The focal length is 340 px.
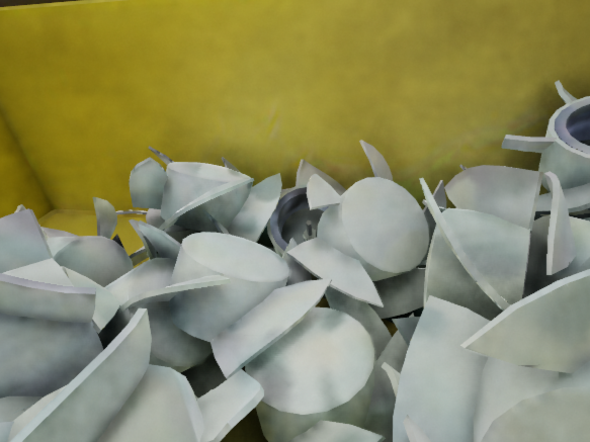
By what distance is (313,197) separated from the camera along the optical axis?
0.256ft

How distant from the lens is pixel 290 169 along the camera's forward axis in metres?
0.127

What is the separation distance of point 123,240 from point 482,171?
5.14 inches

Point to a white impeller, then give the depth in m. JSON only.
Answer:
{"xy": [380, 227], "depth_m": 0.081}

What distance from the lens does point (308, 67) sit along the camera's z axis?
0.106 metres

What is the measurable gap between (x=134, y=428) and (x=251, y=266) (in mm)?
36

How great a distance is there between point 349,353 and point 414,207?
1.66 inches

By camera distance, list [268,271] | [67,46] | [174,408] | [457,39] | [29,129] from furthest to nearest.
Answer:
[29,129]
[67,46]
[457,39]
[268,271]
[174,408]

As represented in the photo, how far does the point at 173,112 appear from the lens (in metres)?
0.124

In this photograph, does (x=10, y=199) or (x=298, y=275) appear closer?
(x=298, y=275)

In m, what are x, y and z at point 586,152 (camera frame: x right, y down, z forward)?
(0.062, -0.015, 0.071)

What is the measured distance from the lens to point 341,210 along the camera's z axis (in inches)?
3.21

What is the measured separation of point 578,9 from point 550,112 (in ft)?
0.087

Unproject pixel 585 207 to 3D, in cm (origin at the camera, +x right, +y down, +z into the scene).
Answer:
(6.0, -0.3, 6.8)

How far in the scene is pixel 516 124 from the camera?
0.335ft

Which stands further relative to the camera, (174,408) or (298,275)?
(298,275)

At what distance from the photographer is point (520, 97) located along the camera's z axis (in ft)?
0.321

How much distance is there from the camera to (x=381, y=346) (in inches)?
3.11
